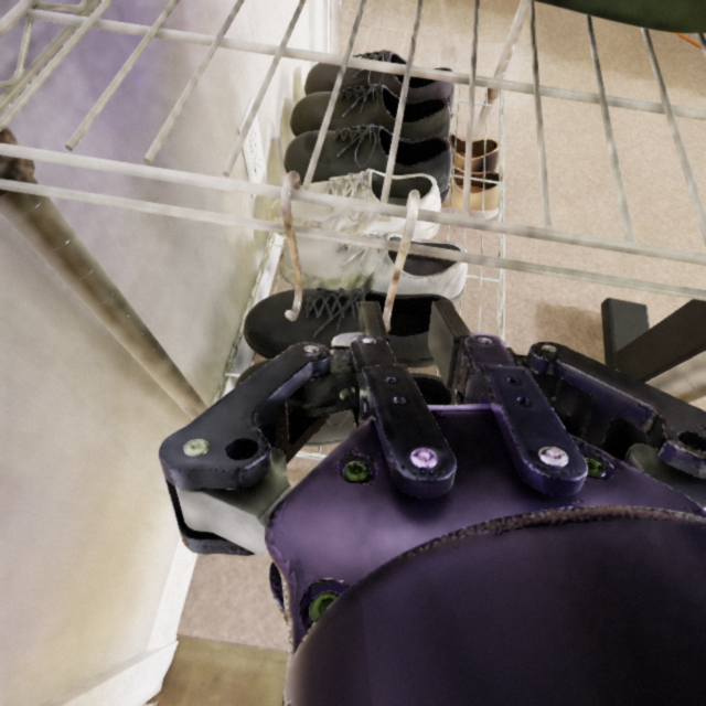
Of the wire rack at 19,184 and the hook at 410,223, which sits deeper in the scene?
The wire rack.
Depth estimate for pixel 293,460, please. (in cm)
~67.5 cm.
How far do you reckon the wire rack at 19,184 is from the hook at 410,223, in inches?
~6.4 in.
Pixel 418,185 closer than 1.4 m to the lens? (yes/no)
Yes.
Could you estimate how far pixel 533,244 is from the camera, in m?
~0.918 m.
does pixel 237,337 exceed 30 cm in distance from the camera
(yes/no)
Yes.
